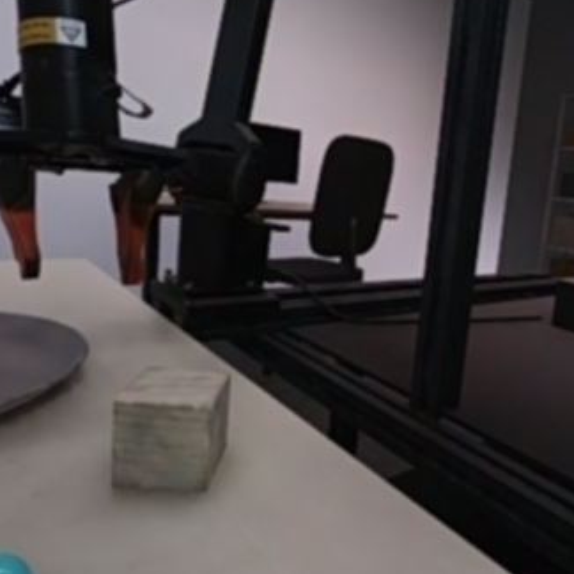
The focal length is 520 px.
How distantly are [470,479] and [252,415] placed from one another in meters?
0.161

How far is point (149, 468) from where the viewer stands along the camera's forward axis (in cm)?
29.4

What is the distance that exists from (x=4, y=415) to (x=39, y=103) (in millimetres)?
200

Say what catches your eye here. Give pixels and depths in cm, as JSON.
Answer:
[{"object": "plain wooden block", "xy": [153, 454], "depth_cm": 29.2}]

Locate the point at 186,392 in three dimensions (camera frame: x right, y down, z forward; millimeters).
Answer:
(-49, 55, 298)

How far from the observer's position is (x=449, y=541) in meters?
0.253

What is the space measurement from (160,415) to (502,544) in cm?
47.7

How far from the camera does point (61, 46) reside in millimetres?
355

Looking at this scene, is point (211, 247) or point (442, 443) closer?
point (442, 443)

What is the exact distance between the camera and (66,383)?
1.415 ft

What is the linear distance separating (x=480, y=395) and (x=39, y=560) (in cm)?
34.2

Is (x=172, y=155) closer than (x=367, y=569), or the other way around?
(x=367, y=569)

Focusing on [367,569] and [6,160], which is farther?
[6,160]

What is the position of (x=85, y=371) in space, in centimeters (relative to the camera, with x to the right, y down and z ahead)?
(-15.2, 6.5, 45.6)

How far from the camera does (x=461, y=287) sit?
40.3cm

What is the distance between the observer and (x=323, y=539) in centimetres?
25.7

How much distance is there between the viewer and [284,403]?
2.195 m

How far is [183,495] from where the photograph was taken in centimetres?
29.3
